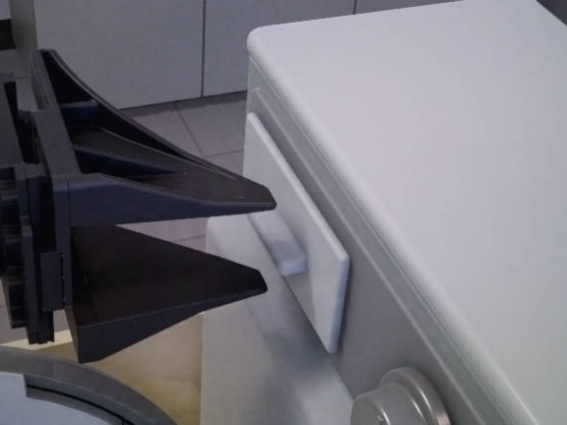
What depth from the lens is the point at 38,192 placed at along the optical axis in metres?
0.370

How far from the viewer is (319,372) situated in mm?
428

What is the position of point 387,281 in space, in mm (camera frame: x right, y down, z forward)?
(36, 24, 359)

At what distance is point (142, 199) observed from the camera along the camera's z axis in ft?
1.238

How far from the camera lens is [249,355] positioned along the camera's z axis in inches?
18.79

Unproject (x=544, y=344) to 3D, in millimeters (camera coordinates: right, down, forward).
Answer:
(77, 39, 312)

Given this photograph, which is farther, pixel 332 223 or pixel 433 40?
pixel 433 40

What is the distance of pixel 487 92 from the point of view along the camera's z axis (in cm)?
42.3

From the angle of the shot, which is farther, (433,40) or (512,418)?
(433,40)

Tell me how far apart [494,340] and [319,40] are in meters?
0.182

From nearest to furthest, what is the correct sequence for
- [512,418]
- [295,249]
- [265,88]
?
1. [512,418]
2. [295,249]
3. [265,88]

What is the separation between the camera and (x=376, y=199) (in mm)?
362

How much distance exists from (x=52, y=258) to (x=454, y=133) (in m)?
0.157

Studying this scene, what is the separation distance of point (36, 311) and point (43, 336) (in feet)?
0.070

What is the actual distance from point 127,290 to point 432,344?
139 mm

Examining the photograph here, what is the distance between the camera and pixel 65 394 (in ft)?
1.650

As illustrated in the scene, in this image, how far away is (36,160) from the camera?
0.408 meters
